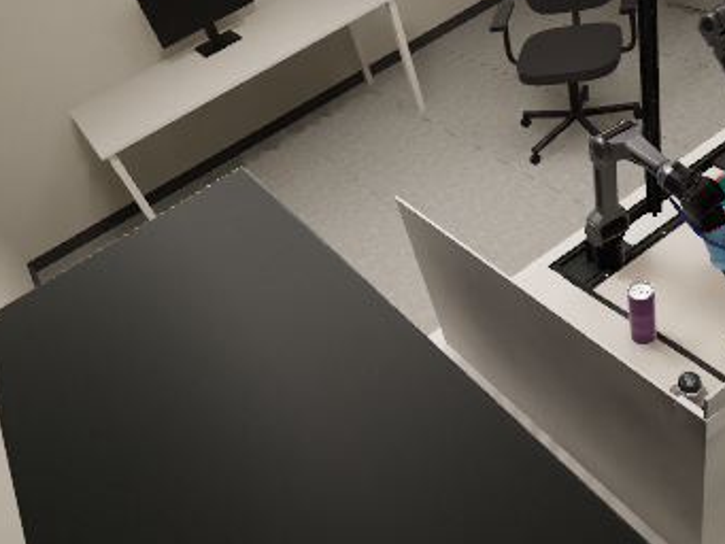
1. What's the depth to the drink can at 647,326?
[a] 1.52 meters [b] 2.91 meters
[a] 1.52 meters
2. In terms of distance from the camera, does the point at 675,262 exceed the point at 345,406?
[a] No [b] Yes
[b] Yes
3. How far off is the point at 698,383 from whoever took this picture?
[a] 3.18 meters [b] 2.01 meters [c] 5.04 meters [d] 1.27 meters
[d] 1.27 meters
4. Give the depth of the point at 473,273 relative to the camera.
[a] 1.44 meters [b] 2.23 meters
[a] 1.44 meters
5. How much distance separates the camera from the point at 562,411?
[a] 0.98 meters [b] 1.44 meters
[b] 1.44 meters
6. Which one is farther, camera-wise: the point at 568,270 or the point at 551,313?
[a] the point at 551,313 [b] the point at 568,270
[b] the point at 568,270
